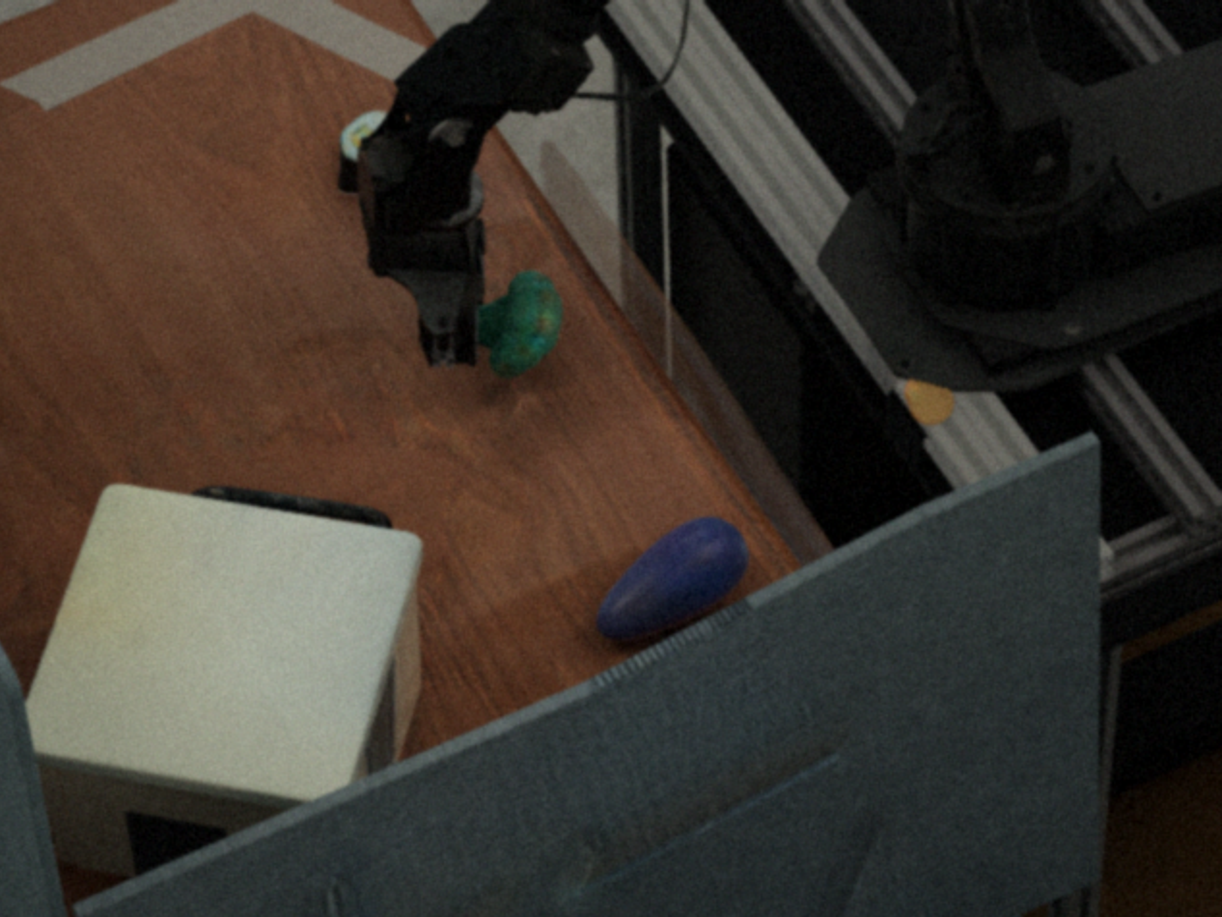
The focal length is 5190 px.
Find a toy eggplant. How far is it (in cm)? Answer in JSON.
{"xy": [649, 603], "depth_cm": 236.7}
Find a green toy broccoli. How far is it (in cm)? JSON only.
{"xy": [529, 309], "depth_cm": 245.1}
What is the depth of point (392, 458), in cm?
246.1
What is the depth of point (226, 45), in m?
2.630
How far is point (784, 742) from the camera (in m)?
2.325
